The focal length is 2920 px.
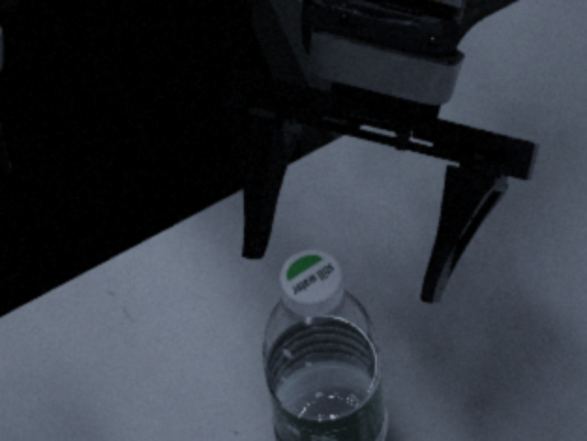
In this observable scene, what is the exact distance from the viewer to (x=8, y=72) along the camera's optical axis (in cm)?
174.2

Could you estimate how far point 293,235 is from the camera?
1.637 metres

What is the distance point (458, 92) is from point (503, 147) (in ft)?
0.678

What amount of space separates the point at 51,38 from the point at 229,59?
0.391 metres

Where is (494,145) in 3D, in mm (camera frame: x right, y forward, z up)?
(101, 1472, 38)

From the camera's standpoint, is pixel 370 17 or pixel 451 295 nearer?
pixel 370 17

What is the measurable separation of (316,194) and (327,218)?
0.017 m

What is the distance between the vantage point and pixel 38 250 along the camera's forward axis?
7.005 ft

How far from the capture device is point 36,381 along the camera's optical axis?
1.603 meters

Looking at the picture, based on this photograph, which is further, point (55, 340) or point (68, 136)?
point (68, 136)

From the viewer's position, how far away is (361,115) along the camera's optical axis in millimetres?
1467

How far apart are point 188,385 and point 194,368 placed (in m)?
0.011

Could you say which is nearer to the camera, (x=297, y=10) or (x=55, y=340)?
(x=55, y=340)

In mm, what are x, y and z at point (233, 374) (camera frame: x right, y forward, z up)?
(-33, 1597, -84)

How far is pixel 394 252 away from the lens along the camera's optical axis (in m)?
1.627

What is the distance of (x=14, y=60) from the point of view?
1735 millimetres

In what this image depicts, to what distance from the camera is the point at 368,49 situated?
140.3cm
